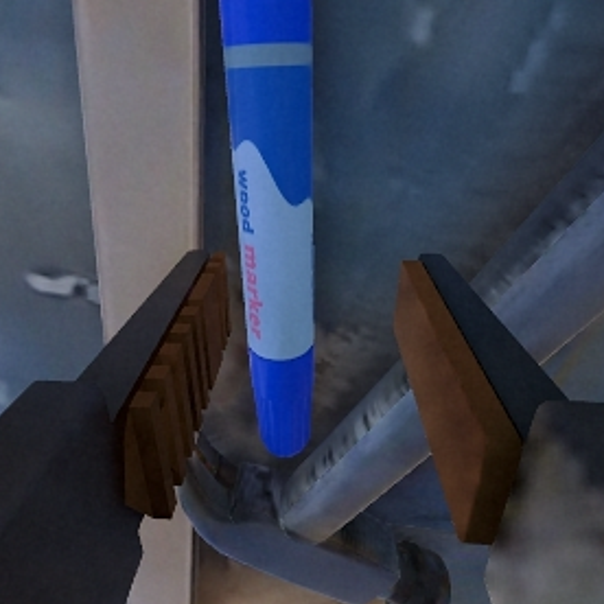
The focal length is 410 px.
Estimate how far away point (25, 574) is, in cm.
2.6
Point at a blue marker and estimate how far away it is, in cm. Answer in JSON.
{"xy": [263, 33], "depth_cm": 7.9}
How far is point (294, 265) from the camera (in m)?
0.101
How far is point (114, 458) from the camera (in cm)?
3.8
